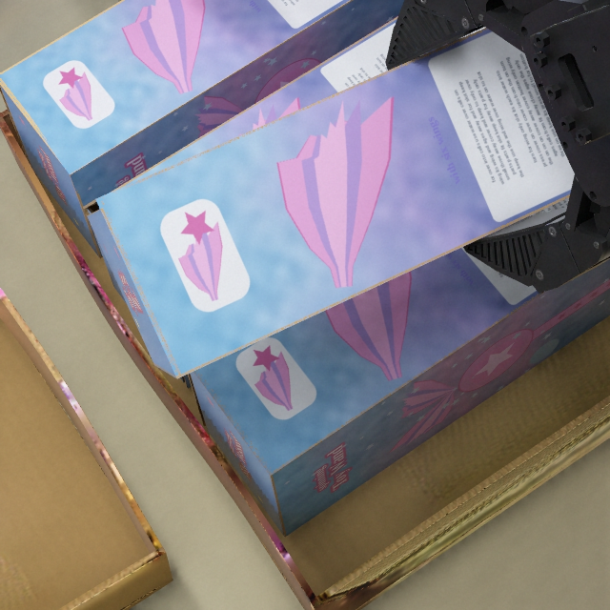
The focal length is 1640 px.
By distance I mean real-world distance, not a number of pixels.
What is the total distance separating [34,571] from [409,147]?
0.360 metres

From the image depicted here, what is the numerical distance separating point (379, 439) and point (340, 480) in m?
0.034

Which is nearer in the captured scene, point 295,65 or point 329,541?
point 329,541

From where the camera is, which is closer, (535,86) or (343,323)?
(535,86)

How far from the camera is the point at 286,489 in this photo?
87.1 cm

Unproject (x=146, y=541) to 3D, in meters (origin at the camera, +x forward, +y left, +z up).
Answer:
(0.914, 0.088, -0.132)

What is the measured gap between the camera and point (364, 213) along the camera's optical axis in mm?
724

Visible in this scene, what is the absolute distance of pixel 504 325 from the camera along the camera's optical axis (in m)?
0.882

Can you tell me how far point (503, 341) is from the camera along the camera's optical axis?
2.954ft

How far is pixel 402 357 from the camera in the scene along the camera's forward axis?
86.7 cm

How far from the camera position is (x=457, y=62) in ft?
2.395

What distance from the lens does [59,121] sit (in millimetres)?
946

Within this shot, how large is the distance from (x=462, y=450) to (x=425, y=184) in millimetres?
260

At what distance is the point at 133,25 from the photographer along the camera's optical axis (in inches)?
38.32

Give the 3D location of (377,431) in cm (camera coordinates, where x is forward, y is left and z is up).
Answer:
(88.8, -3.9, -6.8)

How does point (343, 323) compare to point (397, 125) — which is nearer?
point (397, 125)

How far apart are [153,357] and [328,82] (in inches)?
9.41

